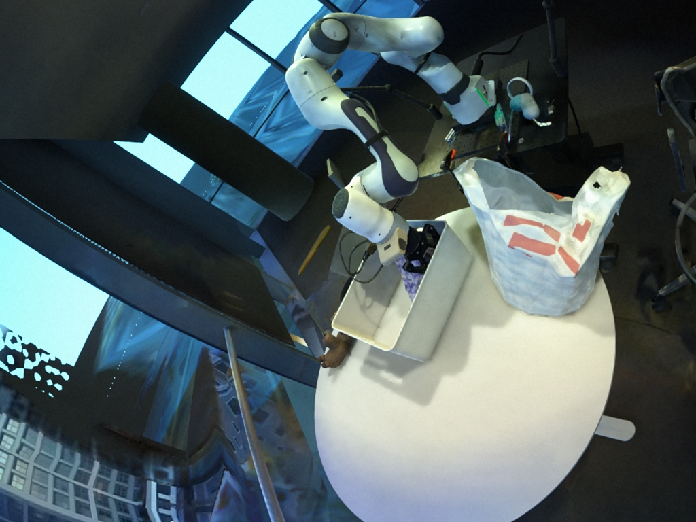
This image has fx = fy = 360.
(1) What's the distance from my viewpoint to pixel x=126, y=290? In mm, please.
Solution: Looks like 1521 mm.
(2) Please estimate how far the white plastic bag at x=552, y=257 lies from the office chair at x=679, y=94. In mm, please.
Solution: It's about 400 mm.
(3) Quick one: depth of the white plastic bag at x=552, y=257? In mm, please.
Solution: Close to 609 mm.
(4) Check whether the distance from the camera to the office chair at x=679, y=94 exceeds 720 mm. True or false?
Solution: false
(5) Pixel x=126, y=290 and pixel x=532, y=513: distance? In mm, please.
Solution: approx 2070 mm
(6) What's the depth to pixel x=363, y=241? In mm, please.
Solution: It's roughly 904 mm from the lens.
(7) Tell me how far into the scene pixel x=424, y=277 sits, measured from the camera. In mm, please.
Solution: Close to 869 mm.
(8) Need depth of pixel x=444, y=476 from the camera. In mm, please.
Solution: I'd estimate 704 mm.
